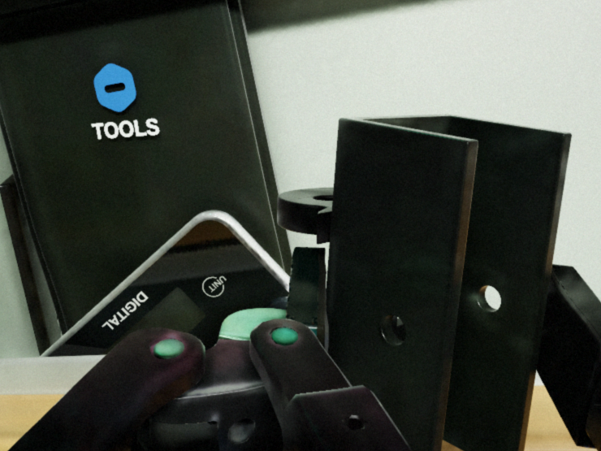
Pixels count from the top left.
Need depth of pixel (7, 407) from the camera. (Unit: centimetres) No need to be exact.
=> 28 cm.
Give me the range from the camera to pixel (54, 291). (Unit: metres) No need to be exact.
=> 0.40 m.
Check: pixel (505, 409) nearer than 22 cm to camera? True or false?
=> True.
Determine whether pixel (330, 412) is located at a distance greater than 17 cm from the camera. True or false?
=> False.
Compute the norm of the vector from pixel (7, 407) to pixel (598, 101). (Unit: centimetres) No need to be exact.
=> 27 cm.
